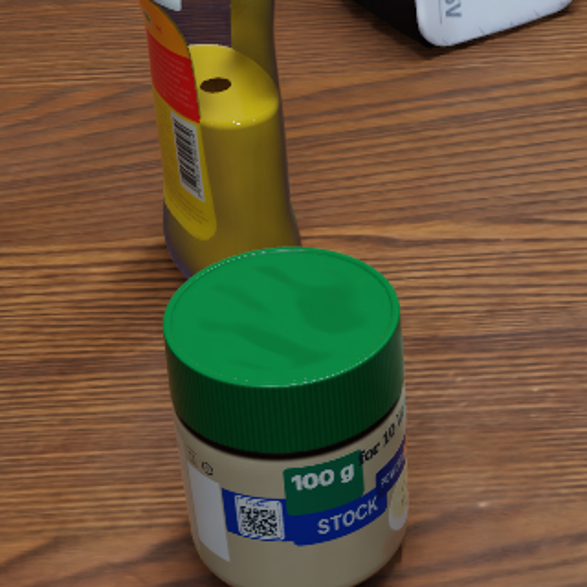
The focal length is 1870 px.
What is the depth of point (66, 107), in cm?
79.4
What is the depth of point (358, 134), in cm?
77.2
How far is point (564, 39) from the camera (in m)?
0.836
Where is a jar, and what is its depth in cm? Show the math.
Pixel: (351, 487)
Opposite edges: (187, 502), (406, 484)
Size in the image = √((406 - 187)² + (502 - 484)²) = 220 px
Real size ≈ 6.4 cm
Distance from the camera = focal length × real size / size in the image = 1870 × 6.4 / 220 = 54.4 cm
